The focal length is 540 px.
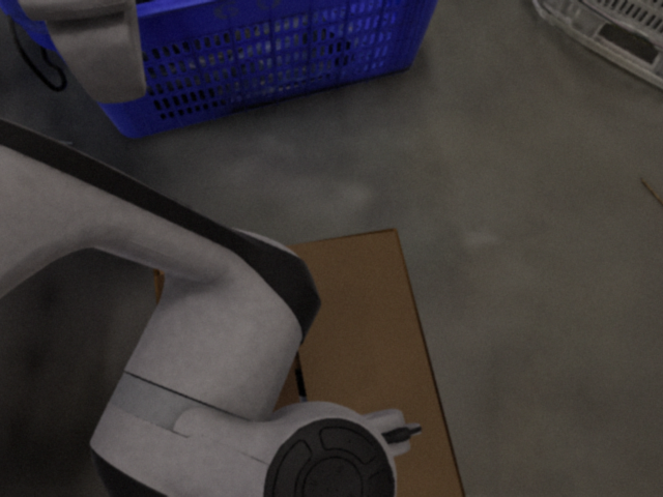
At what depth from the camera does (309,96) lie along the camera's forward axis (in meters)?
0.942

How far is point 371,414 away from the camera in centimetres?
50.1

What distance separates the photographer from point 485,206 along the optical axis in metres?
0.889

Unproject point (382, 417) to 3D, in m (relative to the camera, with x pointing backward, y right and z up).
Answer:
(-0.461, 0.044, -0.144)

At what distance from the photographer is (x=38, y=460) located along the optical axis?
0.744 meters

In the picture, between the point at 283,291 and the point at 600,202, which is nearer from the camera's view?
the point at 283,291

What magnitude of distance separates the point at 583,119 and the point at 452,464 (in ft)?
2.212

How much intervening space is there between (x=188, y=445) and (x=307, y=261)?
0.349 meters

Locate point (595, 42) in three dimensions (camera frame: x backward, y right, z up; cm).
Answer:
(-98.7, 48.7, 38.0)

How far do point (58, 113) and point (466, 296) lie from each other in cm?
72.5

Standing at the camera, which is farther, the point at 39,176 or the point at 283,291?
the point at 283,291

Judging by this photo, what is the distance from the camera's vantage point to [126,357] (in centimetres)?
79.1

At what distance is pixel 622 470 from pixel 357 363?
0.464 meters

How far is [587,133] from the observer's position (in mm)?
942

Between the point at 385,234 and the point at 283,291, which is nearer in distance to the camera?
the point at 283,291

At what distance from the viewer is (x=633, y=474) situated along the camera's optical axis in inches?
30.04

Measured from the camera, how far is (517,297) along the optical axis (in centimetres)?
84.1
